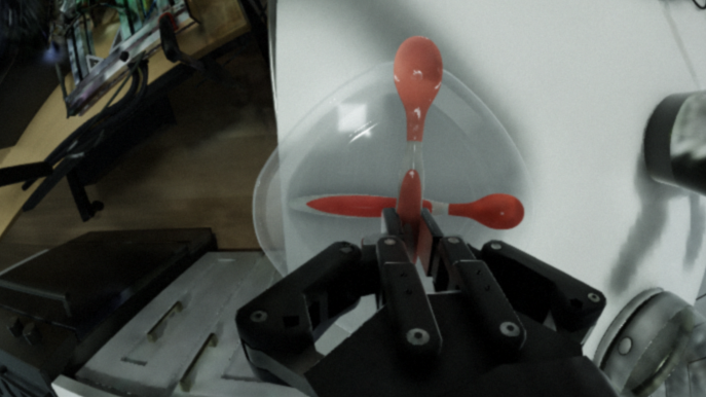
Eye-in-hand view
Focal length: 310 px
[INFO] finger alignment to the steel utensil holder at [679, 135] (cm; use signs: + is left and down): (-27, -8)
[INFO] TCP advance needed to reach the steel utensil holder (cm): 2
